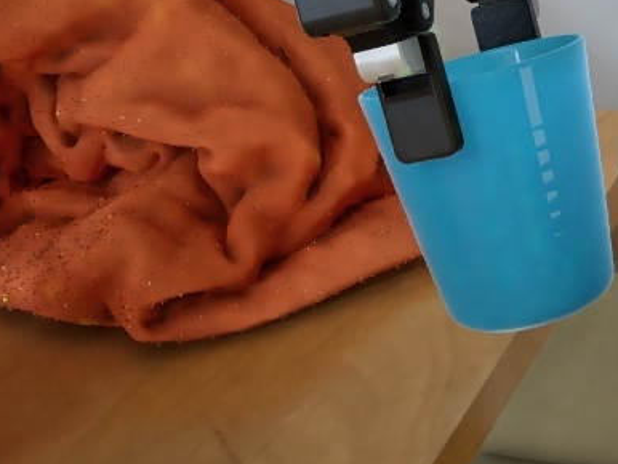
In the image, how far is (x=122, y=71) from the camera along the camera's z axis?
63.9cm

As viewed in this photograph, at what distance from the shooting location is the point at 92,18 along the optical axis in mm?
655

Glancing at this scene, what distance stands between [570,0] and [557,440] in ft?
0.841

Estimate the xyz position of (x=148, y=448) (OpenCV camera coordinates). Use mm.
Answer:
(-61, 83, 538)

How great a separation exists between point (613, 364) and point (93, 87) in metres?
0.324

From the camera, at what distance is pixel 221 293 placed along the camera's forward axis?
1.995 ft

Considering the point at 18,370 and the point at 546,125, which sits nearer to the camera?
the point at 546,125

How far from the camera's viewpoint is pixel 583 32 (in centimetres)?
77.2

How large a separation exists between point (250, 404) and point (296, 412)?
2.1 cm

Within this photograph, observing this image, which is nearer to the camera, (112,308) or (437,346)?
(437,346)

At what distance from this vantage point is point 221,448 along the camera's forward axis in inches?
20.80

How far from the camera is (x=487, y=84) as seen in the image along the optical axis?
16.22 inches

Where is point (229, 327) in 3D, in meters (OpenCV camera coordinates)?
(-0.033, 0.040, 0.594)

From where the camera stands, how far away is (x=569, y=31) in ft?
2.544

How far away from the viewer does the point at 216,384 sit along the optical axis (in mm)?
568

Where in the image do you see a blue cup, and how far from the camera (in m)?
(533, 165), 0.421 m

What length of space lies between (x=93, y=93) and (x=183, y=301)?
112 mm

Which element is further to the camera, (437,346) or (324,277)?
(324,277)
